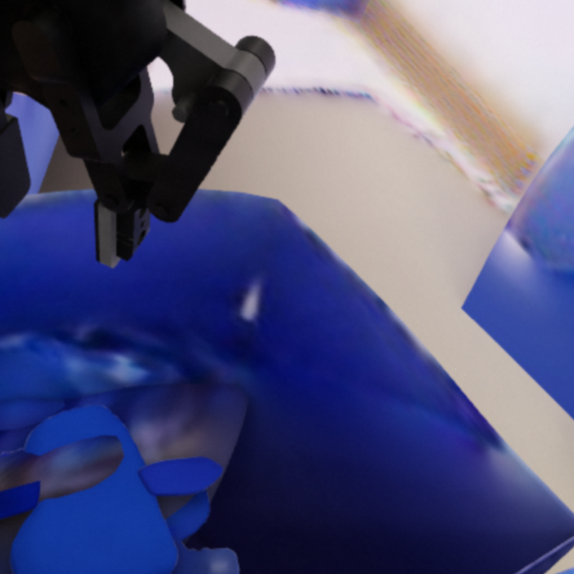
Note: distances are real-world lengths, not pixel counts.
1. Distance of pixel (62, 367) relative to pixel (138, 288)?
0.150 metres
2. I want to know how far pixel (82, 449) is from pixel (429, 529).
0.403 metres
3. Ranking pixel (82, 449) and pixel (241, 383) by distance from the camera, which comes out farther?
Pixel (241, 383)
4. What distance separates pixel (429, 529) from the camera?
0.663 metres
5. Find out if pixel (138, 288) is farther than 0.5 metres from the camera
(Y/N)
Y
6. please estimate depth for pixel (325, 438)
0.761 metres
